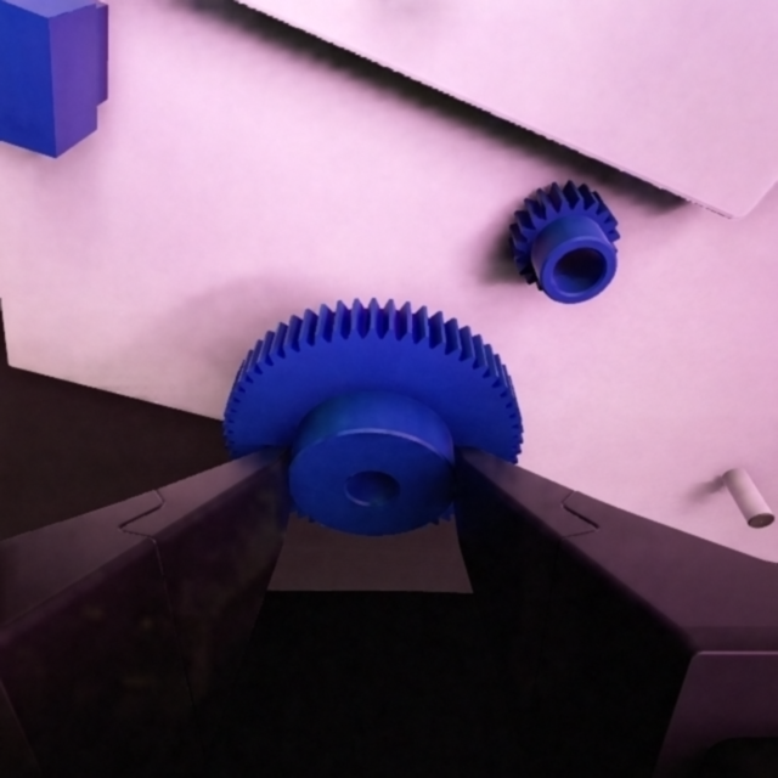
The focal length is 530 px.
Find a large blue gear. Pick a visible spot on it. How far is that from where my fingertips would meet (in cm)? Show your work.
Where the fingertips would meet: pixel (379, 462), depth: about 11.1 cm
Large blue gear: pixel (399, 375), depth: about 9.9 cm
Ahead = object depth - fingertip depth = 9.9 - 11.1 = -1.2 cm
Right of the fingertips: about 0.4 cm
Down from the fingertips: about -1.8 cm
Straight-line distance = sqrt(ahead^2 + right^2 + down^2) = sqrt((-1.2)^2 + 0.4^2 + (-1.8)^2) = 2.2 cm
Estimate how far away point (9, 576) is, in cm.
4.7
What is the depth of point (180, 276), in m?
0.13
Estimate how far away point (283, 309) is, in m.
0.14
